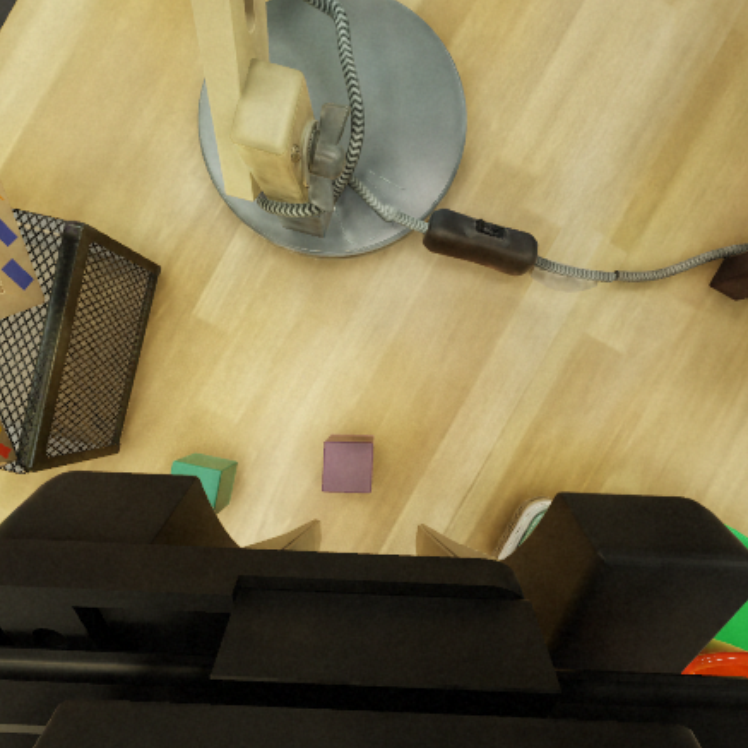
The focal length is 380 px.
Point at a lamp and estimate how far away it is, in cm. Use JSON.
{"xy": [362, 165], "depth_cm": 20.4}
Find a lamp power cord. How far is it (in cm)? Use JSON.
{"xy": [690, 264], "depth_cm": 21.1}
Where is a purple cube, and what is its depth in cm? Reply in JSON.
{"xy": [350, 476], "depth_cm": 19.3}
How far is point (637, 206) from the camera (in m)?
0.217
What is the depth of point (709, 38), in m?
0.216
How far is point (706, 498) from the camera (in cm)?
21.8
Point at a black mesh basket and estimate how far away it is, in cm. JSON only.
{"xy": [64, 343], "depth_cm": 16.1}
